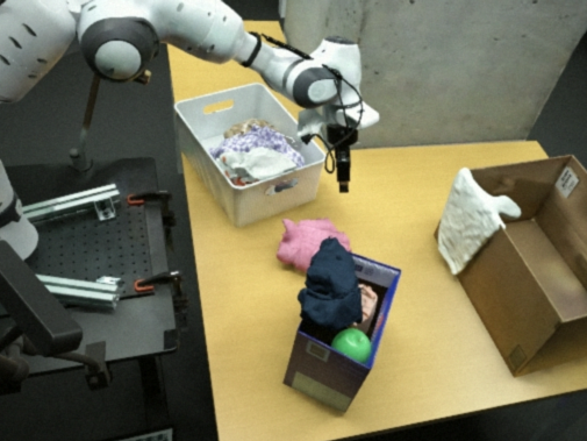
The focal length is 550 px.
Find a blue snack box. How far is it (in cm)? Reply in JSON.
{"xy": [335, 369], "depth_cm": 111.2}
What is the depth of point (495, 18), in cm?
157.2
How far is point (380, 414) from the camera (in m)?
1.236
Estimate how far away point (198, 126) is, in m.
1.669
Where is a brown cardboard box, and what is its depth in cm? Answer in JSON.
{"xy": [572, 237], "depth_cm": 158.8}
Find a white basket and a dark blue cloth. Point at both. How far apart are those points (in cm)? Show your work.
White basket: at (199, 134), depth: about 169.3 cm
Dark blue cloth: at (323, 312), depth: about 105.6 cm
Gap in the image plane: about 59.9 cm
Depth gap = 169.3 - 105.6 = 63.7 cm
Distance = sqrt(gap in the image plane^2 + depth gap^2) = sqrt(59.9^2 + 63.7^2) = 87.4 cm
